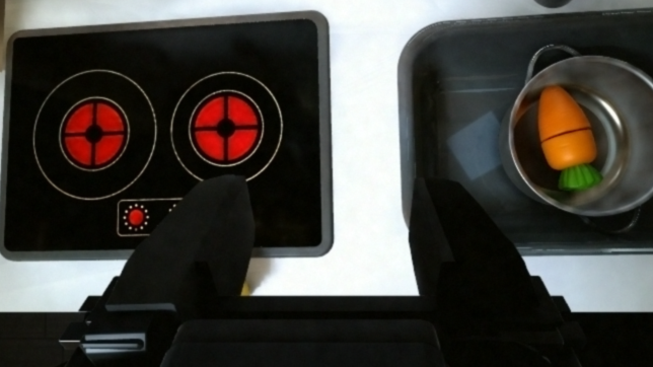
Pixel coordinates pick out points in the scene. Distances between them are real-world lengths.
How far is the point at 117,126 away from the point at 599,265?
1.264 feet

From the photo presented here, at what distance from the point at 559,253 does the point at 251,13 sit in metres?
0.299

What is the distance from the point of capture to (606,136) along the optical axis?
1.012ft

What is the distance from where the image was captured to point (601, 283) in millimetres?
253

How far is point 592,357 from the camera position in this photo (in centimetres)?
74.9

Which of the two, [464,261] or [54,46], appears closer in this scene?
[464,261]

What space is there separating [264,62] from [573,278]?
0.283 metres

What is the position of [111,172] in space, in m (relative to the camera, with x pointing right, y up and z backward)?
(-0.173, 0.009, -0.308)

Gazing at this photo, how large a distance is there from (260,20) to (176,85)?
0.085m

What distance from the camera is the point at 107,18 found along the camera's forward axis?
0.319m

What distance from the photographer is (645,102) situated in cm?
27.2

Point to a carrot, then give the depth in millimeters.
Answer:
(553,122), 286 millimeters

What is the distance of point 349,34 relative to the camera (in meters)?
0.288

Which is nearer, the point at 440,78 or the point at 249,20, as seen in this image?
the point at 249,20

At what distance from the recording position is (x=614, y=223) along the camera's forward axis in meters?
0.301

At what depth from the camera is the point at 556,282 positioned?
0.846 feet

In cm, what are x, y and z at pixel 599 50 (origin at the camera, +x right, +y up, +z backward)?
(22.6, 11.0, -28.7)

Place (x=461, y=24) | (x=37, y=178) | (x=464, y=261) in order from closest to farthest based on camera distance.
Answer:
(x=464, y=261) < (x=461, y=24) < (x=37, y=178)
